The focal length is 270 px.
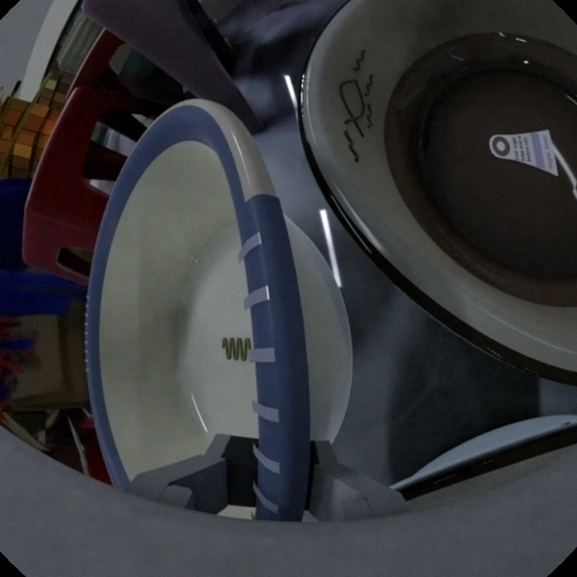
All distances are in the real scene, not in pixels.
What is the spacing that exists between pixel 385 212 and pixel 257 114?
33.9cm

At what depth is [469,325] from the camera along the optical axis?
0.092 meters

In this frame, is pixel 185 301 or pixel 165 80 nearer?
pixel 185 301

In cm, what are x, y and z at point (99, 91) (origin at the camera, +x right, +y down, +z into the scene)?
(-35.0, -36.3, 31.5)

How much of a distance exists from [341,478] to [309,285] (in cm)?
8.4

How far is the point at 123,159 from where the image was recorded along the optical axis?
1.816 feet

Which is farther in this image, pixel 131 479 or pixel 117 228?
pixel 117 228

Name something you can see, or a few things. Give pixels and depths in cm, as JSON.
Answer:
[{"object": "red stool", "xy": [58, 212], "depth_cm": 25.3}]

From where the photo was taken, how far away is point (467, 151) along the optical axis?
7.31 inches

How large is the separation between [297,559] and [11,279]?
0.880 m

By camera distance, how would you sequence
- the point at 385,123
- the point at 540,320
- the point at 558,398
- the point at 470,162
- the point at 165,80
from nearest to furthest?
the point at 540,320, the point at 558,398, the point at 470,162, the point at 385,123, the point at 165,80

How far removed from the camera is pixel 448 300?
98mm

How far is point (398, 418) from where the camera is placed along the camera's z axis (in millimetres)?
211

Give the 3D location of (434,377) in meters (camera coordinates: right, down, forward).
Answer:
(0.124, 0.076, 0.197)

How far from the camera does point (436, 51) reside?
0.172 m

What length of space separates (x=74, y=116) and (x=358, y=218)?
1.586 feet

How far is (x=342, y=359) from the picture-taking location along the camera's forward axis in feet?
0.464

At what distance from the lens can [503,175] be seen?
0.166 metres
